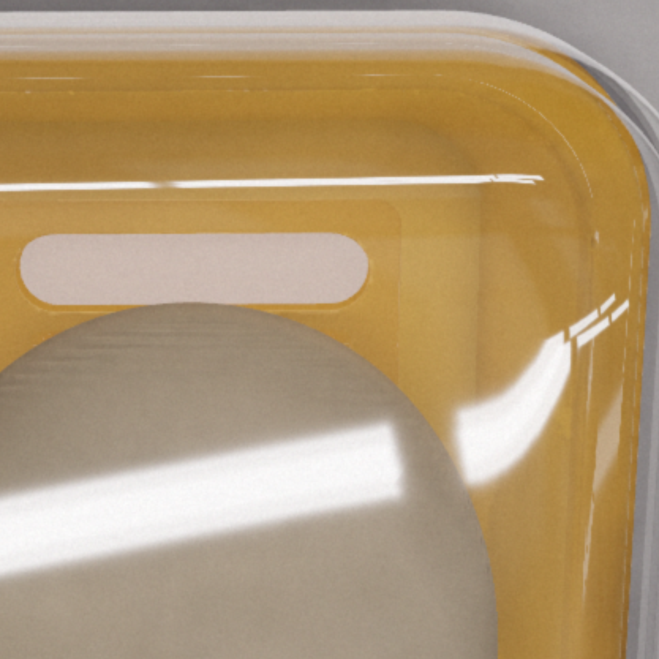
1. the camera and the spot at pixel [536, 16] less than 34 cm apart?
Yes.
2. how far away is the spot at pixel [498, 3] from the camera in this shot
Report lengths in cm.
15.8 cm.
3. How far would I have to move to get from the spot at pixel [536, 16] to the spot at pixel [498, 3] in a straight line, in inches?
0.2 in.
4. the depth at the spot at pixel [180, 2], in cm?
15.7 cm.
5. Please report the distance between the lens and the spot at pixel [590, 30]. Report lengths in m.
0.160 m.
